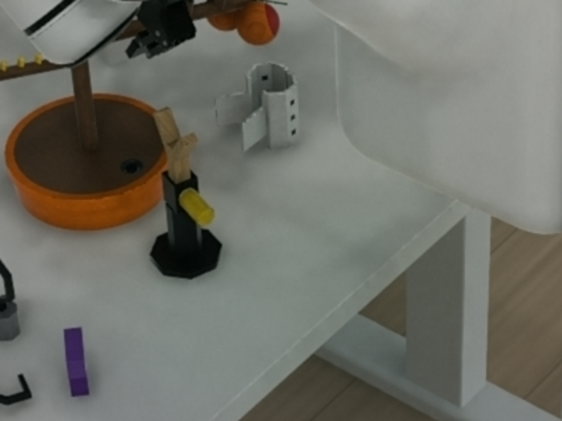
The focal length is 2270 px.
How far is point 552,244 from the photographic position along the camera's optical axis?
2815 millimetres

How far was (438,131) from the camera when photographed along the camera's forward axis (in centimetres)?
134.3

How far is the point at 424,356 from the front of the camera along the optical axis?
2555 millimetres

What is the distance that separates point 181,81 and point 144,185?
0.177 metres

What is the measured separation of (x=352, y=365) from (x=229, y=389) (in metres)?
1.039

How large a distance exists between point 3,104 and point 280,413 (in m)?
0.844

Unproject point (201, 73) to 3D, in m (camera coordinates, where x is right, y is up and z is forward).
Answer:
(-0.066, 0.114, 1.888)

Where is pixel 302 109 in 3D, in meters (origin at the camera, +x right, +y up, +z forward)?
(0.018, 0.082, 1.846)

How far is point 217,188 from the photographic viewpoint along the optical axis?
177.6 cm

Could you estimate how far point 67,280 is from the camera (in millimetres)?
1701

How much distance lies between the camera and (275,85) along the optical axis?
181.5cm

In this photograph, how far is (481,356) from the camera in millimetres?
2549

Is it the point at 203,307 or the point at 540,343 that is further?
the point at 540,343

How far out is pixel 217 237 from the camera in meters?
1.732

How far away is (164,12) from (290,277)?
0.721 feet

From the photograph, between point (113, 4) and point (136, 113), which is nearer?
point (113, 4)

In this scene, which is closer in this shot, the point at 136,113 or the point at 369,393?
the point at 136,113
